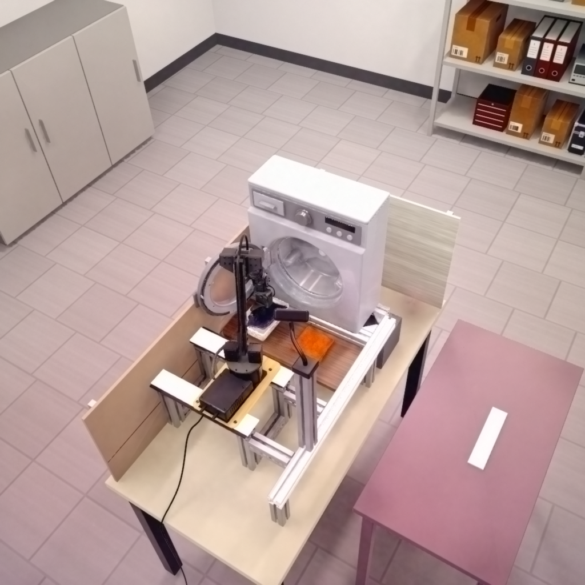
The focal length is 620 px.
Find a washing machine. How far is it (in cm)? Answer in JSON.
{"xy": [347, 222], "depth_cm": 159.5}
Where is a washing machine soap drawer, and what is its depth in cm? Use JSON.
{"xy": [268, 201], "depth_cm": 170.0}
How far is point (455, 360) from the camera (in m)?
1.992
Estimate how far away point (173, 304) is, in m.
3.205
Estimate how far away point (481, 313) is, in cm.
308.3
